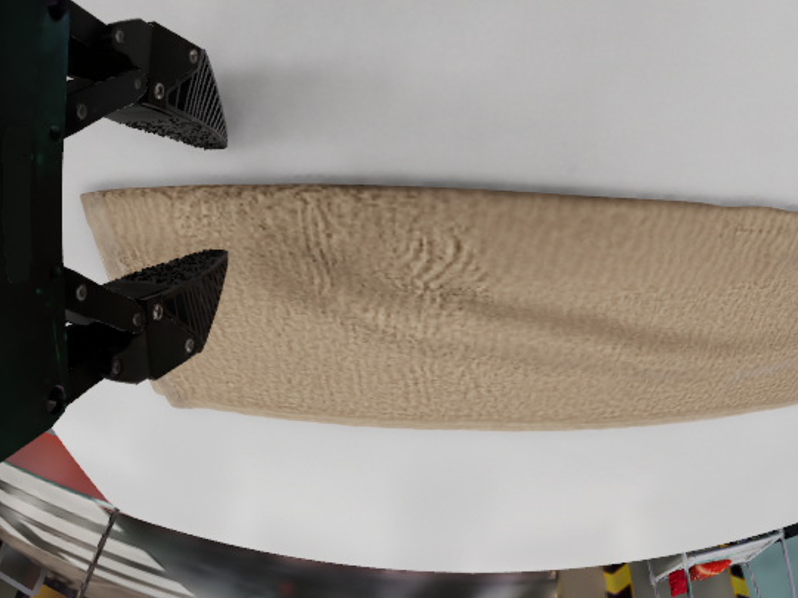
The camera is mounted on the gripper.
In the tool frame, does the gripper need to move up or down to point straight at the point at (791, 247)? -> down
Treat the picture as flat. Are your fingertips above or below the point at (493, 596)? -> above
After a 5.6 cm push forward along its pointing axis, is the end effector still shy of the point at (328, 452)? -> yes
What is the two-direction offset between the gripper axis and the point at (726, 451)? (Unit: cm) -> right: 34.8, down: 20.3
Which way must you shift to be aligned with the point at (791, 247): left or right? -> right
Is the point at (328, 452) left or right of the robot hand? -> right
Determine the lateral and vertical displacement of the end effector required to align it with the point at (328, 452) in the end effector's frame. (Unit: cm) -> right: 2.3, down: 17.9
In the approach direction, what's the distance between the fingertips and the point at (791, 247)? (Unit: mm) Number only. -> 12
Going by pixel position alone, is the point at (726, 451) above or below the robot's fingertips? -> below
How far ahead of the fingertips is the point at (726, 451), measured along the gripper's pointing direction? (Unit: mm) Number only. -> 108
